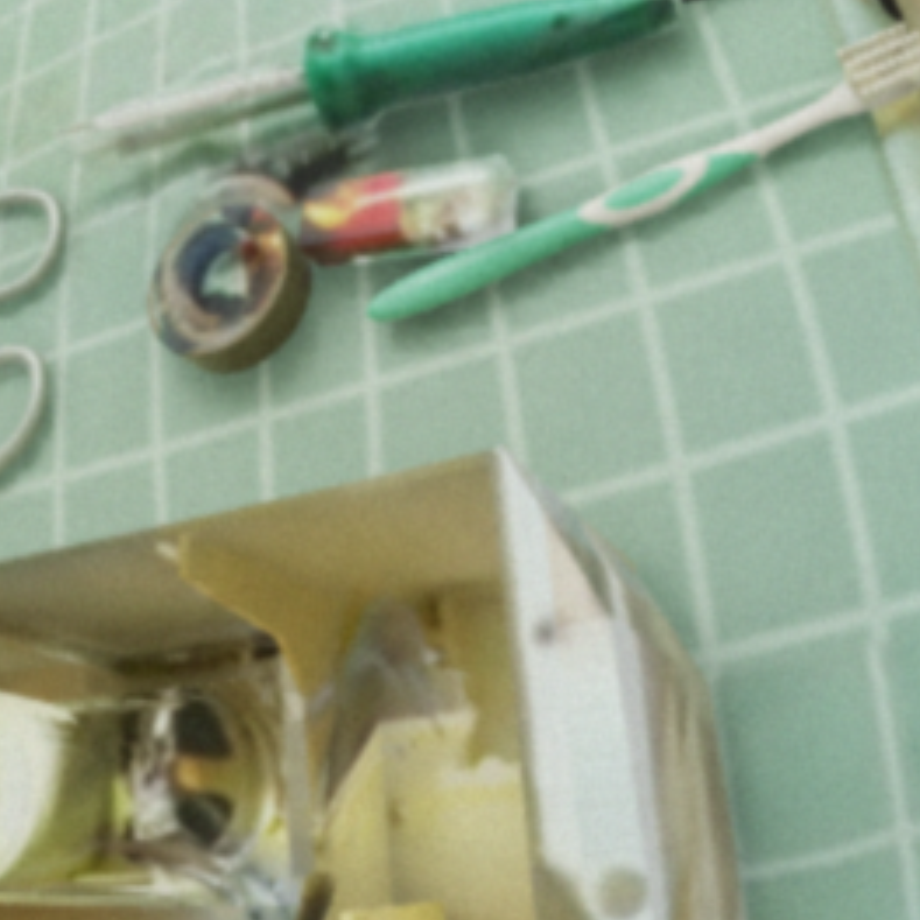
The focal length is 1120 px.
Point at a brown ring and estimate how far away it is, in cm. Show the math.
Position in the image: (246, 299)
Edges: (169, 349), (288, 231)
Span in the image = √((288 - 169)² + (349 - 231)²) = 168 px
Physical span ≈ 5.6 cm
Distance = focal length × physical span / span in the image = 1120 × 5.6 / 168 = 37.3 cm
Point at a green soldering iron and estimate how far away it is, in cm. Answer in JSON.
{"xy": [554, 36], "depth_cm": 34.9}
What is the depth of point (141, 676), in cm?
33.4
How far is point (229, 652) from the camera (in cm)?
32.3
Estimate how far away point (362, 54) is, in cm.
36.5
